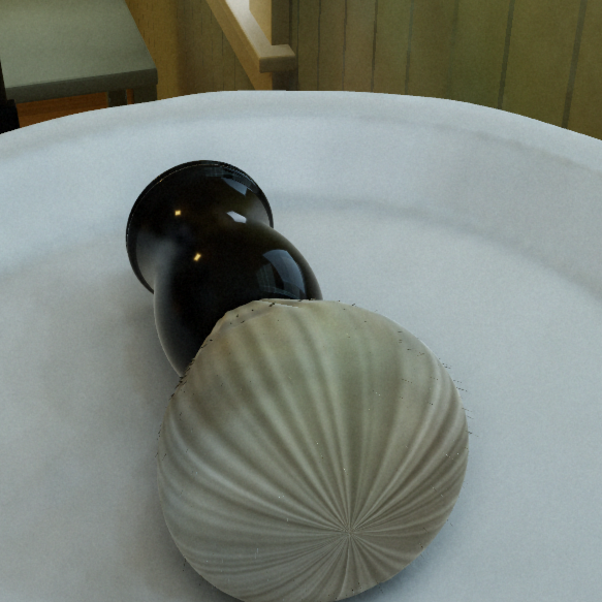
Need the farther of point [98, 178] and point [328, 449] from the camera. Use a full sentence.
Between point [98, 178] and point [328, 449], the object deeper in the scene is point [98, 178].

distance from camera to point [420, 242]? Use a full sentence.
In camera coordinates, point [420, 242] has a depth of 29.4 cm.

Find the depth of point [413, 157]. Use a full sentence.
The camera sees point [413, 157] at a depth of 30.6 cm.

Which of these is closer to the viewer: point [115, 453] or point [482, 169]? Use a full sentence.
The nearer to the camera, of point [115, 453] and point [482, 169], is point [115, 453].

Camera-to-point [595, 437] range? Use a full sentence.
Judging by eye, point [595, 437] is 23.5 cm from the camera.

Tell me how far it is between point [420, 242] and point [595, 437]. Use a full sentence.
distance from point [420, 242] to point [595, 437] is roughly 7.9 cm

